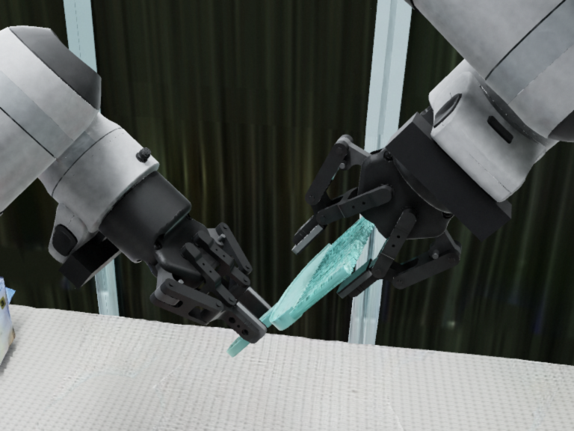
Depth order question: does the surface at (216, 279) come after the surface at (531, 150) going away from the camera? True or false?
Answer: true
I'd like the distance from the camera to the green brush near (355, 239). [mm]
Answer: 558 mm
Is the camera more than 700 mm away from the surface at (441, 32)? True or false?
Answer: false
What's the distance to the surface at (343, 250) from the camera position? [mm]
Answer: 566 mm
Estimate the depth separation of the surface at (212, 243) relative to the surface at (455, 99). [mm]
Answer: 186 mm
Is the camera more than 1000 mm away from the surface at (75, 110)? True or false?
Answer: false
